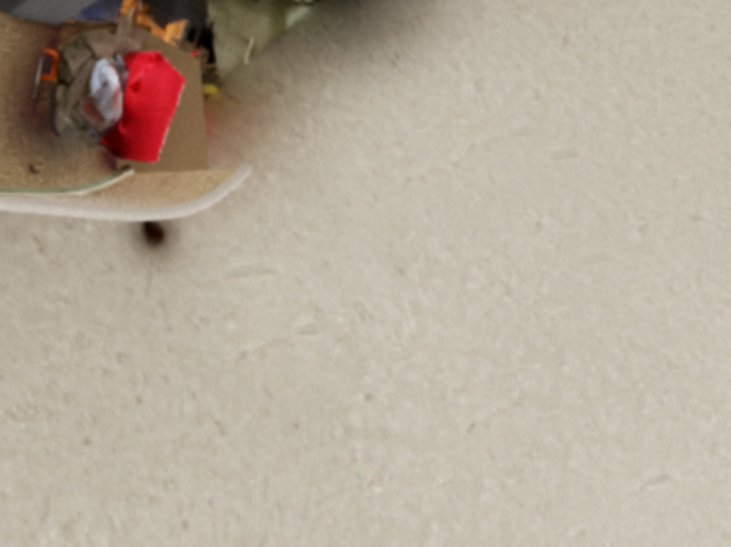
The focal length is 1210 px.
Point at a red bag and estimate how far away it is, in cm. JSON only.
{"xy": [135, 133], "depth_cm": 318.0}
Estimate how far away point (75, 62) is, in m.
3.186
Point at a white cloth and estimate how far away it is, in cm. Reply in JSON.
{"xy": [98, 105], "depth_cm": 314.4}
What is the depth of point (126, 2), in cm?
365.2
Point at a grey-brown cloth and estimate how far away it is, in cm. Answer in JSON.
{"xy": [107, 46], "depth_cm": 324.0}
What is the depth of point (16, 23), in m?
3.146
